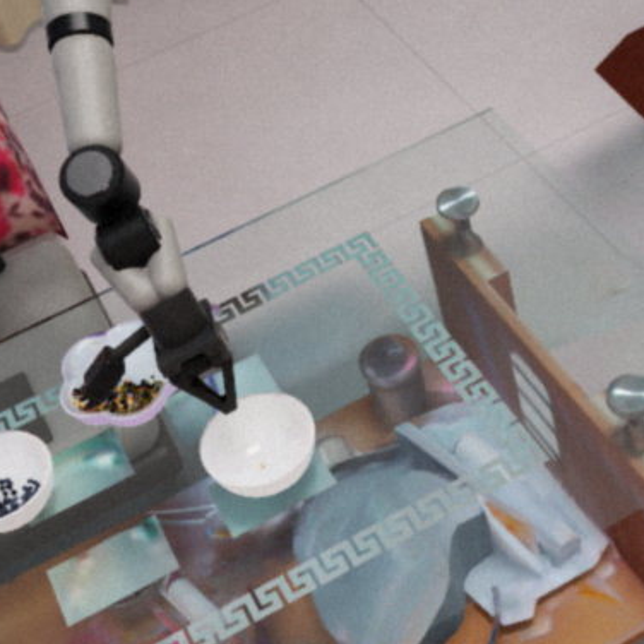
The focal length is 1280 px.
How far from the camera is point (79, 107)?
4.083 feet

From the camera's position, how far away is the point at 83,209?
122.8 centimetres

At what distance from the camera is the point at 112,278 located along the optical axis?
1240mm

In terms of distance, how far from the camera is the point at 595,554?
1572 mm

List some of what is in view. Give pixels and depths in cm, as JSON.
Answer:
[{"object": "white bowl", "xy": [274, 415], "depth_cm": 136.4}]

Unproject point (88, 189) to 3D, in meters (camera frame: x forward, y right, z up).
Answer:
(1.215, -0.218, 0.124)

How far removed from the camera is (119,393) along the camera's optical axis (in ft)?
4.84

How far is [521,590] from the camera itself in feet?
5.11

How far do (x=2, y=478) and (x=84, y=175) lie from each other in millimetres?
383

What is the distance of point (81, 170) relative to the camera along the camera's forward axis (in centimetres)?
122.1

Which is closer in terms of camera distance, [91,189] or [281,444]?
[91,189]

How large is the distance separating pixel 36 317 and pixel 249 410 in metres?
0.71

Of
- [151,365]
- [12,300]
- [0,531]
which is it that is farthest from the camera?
[12,300]

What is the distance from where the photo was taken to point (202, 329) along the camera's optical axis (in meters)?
1.25

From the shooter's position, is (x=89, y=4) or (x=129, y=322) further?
(x=129, y=322)

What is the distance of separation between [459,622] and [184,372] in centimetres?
53.1

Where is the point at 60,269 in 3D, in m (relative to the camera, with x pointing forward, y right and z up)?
(2.043, -0.410, 0.082)

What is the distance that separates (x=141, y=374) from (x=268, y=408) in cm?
20.0
